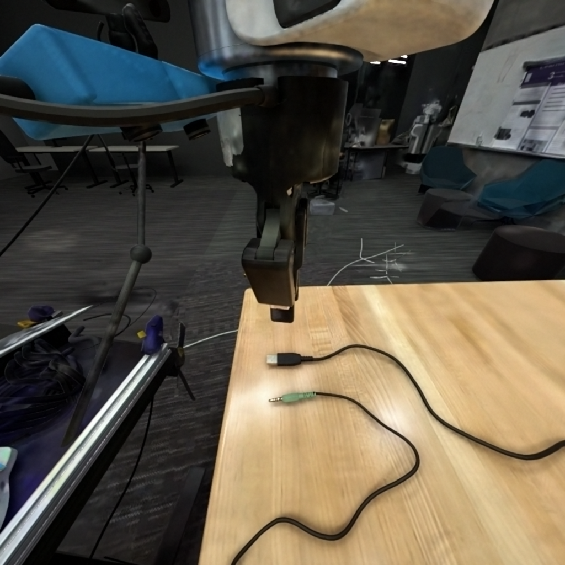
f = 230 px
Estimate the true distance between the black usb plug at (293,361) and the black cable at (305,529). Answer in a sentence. That's roughly 5.5 inches.
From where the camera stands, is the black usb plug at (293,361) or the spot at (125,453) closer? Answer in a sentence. It looks like the black usb plug at (293,361) is nearer.
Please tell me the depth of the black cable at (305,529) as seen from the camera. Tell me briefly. Close to 6.4 inches.
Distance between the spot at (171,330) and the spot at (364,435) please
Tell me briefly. Just about 64.9 inches.
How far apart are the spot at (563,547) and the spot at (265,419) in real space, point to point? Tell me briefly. 9.1 inches
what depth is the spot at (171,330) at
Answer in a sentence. The camera is 63.3 inches from the spot at (171,330).
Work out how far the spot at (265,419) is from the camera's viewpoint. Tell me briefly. 9.1 inches.
